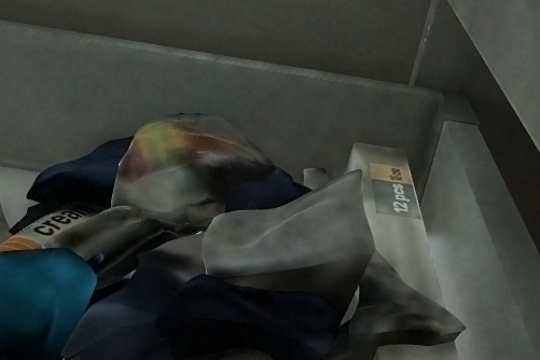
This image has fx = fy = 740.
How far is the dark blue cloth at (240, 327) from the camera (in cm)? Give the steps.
True span ≈ 5.0 cm
Endpoints: (157, 316), (336, 340)
Apparent span = √((336 − 157)² + (340 − 316)²) = 181 px
Distance = focal length × true span / apparent span = 740 × 5.0 / 181 = 20.4 cm
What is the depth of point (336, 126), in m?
0.383
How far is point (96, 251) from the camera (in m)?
0.269
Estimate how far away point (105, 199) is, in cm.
32.3
